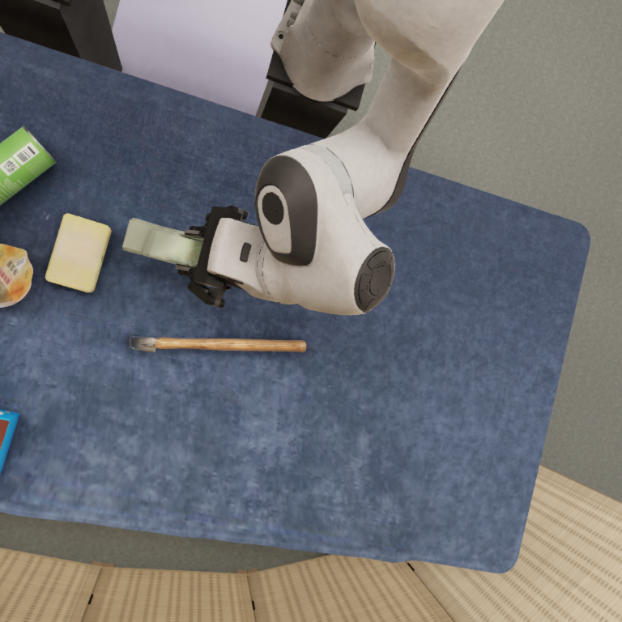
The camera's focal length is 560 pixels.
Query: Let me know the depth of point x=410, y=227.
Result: 103.2 centimetres.
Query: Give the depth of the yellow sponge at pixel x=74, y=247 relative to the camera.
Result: 87.8 centimetres.
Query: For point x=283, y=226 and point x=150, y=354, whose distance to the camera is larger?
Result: Point x=150, y=354.
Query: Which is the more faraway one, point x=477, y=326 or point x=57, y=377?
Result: Point x=477, y=326.
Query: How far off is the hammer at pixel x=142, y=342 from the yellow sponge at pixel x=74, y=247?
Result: 19.0 centimetres.
